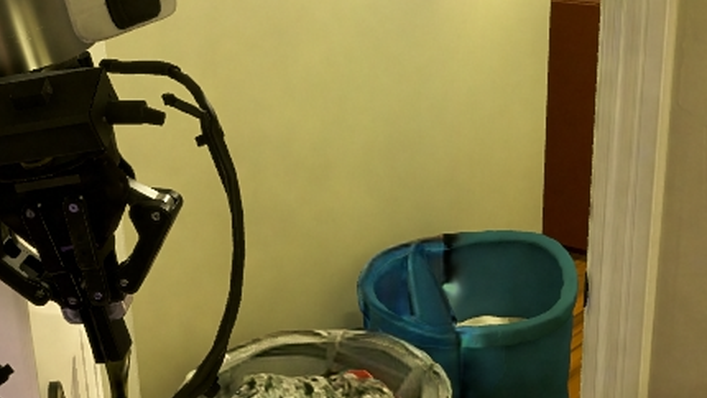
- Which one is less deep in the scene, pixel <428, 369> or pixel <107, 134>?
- Pixel <107, 134>.
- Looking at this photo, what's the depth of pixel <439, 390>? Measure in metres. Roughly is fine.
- 1.9 metres.
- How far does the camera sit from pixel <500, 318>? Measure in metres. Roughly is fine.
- 2.4 metres.
